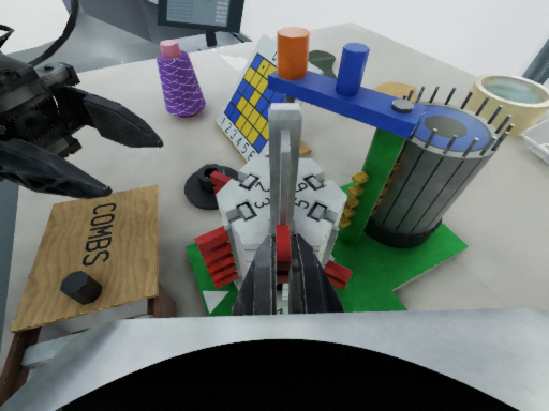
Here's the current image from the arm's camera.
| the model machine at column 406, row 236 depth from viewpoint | 23.9 cm. |
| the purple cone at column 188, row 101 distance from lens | 40.1 cm. |
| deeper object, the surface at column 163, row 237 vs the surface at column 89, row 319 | The surface at column 163, row 237. |
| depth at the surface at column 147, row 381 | 1.9 cm. |
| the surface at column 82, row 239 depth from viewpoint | 21.9 cm. |
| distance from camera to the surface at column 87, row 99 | 15.9 cm. |
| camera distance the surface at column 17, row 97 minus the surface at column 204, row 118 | -28.3 cm. |
